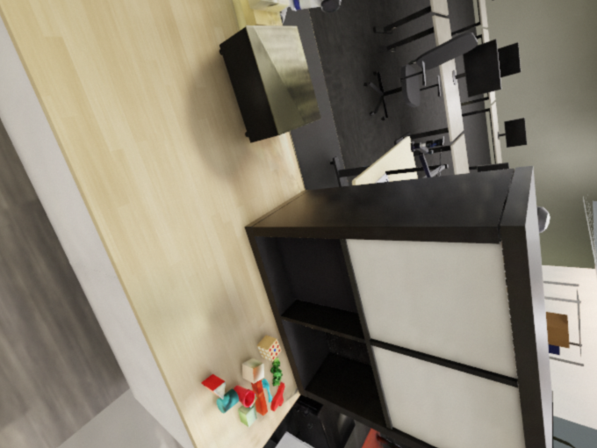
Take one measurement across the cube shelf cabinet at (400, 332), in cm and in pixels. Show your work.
Real size ~ 83.3 cm
Opposite edges: (387, 181), (411, 447)
Size in the image = sqrt((411 - 387)**2 + (447 - 181)**2) = 267 px
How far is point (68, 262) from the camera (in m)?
1.430
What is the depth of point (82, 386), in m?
1.452
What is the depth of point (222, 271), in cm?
101.3
